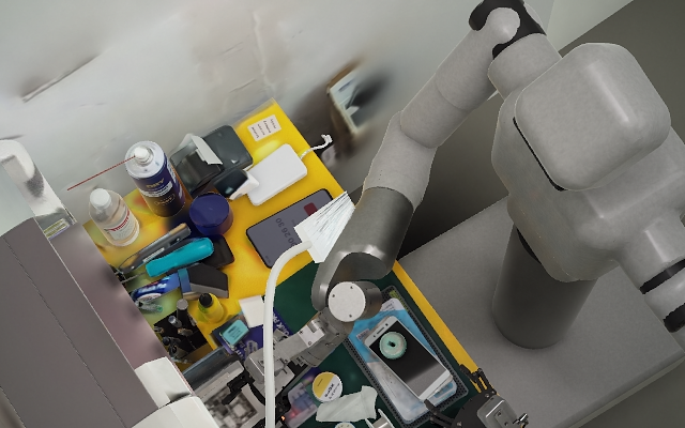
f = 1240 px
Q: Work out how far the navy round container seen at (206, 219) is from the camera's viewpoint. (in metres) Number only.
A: 2.09
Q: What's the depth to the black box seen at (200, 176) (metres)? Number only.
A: 2.10
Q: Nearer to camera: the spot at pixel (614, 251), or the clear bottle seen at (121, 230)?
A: spot at pixel (614, 251)
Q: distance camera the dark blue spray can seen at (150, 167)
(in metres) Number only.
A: 1.95
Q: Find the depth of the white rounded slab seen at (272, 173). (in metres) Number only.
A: 2.14
